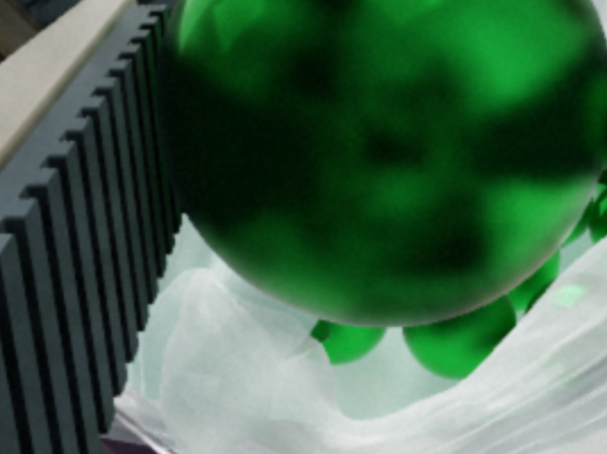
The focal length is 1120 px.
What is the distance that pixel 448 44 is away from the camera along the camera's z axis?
0.076 meters

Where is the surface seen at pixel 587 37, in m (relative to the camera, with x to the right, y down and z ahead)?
(0.021, -0.014, 0.083)

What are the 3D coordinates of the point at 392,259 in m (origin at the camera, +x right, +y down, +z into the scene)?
(0.006, 0.002, 0.081)

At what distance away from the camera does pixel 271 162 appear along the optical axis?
79 mm

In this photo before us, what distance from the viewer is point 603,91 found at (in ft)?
0.277

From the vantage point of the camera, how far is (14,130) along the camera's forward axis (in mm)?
66

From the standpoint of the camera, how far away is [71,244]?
2.62 inches

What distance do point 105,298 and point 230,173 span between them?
14 millimetres

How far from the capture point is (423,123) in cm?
7.6

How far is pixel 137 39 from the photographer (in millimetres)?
87

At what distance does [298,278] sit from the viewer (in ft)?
0.277

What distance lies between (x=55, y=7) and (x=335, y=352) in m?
0.253

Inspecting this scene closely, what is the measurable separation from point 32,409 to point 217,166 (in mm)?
29

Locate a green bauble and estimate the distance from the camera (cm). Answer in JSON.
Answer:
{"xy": [305, 132], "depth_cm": 7.7}
